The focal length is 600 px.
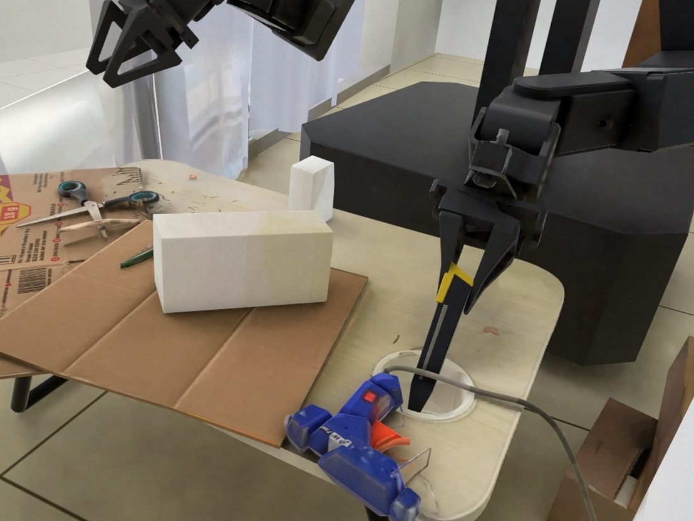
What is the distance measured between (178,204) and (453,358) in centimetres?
39.8

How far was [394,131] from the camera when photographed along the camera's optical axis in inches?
40.48

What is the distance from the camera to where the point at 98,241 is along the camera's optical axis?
62.8 cm

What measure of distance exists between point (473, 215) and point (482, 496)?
229mm

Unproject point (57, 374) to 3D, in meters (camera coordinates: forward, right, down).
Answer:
(0.447, -0.217, 0.085)

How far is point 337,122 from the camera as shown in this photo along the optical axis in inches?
41.14

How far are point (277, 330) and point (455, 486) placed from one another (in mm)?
200

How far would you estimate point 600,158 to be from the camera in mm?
1008

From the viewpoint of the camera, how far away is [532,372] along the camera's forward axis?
0.518 metres

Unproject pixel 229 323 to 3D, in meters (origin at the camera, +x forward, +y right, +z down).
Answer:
(0.523, -0.103, 0.055)

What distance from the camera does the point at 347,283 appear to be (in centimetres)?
60.4

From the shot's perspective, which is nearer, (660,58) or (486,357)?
(486,357)

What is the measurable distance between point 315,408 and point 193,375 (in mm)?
106

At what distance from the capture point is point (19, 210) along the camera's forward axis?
2.200 feet

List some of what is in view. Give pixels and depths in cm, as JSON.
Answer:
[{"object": "blue glue gun", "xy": [345, 441], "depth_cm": 39.4}, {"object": "brown creased cardboard sheet", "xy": [257, 348], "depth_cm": 49.9}, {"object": "white foam block", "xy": [201, 278], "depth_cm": 51.7}]

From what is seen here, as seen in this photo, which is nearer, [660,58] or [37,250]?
[37,250]

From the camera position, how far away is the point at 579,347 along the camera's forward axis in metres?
0.843
